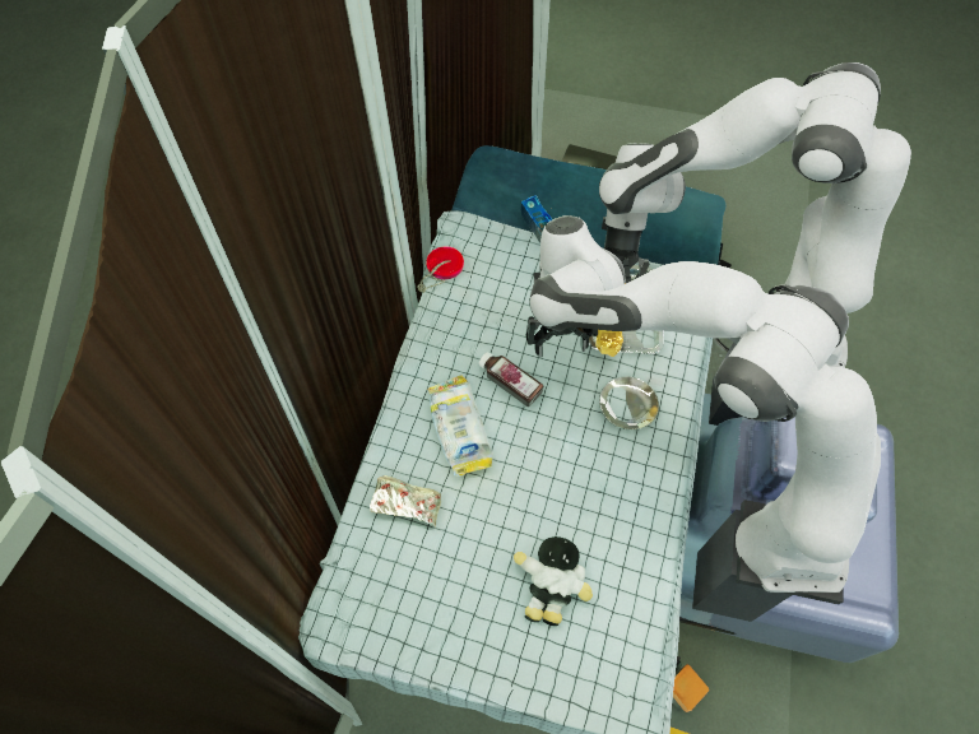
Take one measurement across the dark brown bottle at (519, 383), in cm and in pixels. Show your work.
Actual size ~ 14.3 cm
Edge pixels: (487, 360), (537, 397)
Apparent size = sqrt((537 - 487)**2 + (397 - 360)**2) = 62 px
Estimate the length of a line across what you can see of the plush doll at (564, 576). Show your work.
Actual size ~ 11.7 cm
Edge pixels: (529, 589), (585, 570)
Apparent size = sqrt((585 - 529)**2 + (589 - 570)**2) = 59 px
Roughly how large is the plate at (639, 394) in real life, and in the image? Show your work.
Actual size ~ 13.5 cm
Edge pixels: (599, 403), (659, 403)
Apparent size = 659 - 599 = 60 px
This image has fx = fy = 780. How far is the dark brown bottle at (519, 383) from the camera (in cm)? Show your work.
Distance from the camera = focal length * actual size / apparent size = 780 * 14.3 / 62 = 179.9 cm
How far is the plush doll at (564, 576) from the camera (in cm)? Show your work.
Distance from the camera = focal length * actual size / apparent size = 780 * 11.7 / 59 = 154.7 cm
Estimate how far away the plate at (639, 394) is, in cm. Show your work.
Distance from the camera = focal length * actual size / apparent size = 780 * 13.5 / 60 = 175.5 cm
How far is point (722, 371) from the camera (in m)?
1.085
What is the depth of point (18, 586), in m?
0.596
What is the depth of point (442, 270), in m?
1.906
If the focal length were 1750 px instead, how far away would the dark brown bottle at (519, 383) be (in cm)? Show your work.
Distance from the camera = focal length * actual size / apparent size = 1750 * 14.3 / 62 = 403.6 cm
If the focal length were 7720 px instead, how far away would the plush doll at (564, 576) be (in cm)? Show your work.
Distance from the camera = focal length * actual size / apparent size = 7720 * 11.7 / 59 = 1530.9 cm
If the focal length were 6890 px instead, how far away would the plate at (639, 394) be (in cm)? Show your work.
Distance from the camera = focal length * actual size / apparent size = 6890 * 13.5 / 60 = 1550.2 cm
